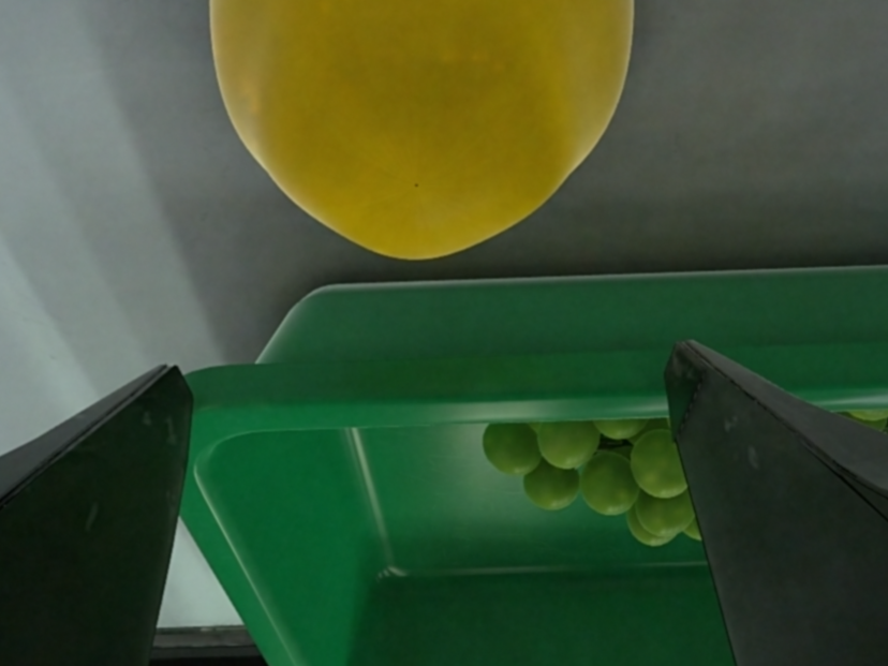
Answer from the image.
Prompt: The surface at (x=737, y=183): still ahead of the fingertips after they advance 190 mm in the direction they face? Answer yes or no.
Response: no

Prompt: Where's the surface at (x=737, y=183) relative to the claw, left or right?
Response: right

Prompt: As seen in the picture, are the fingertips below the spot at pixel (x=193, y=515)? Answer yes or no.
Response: no

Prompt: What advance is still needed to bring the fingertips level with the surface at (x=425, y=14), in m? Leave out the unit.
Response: 0.017

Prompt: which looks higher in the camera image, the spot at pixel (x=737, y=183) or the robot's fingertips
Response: the spot at pixel (x=737, y=183)

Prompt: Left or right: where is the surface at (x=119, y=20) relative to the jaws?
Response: left

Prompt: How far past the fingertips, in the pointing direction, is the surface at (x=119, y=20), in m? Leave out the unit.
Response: 0.088

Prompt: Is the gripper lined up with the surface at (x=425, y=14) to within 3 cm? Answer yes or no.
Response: no

